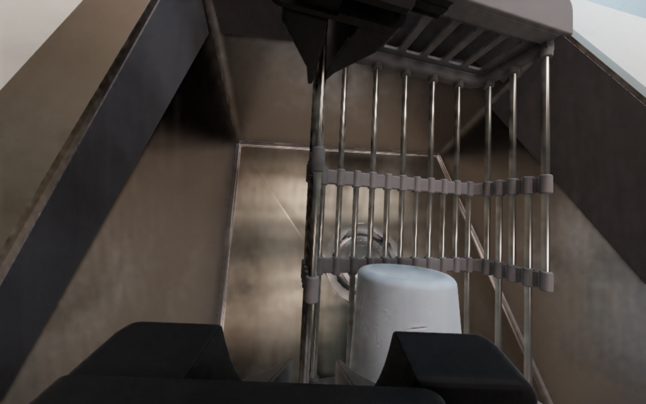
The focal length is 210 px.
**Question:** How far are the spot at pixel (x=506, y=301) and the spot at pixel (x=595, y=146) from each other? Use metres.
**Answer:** 0.202

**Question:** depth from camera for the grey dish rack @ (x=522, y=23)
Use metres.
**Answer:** 0.178

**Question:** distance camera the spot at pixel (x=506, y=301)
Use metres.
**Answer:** 0.284

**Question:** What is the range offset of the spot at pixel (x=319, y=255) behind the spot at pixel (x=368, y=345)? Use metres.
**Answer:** 0.051

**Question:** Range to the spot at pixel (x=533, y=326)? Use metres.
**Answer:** 0.256

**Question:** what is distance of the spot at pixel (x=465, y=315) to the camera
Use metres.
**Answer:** 0.237

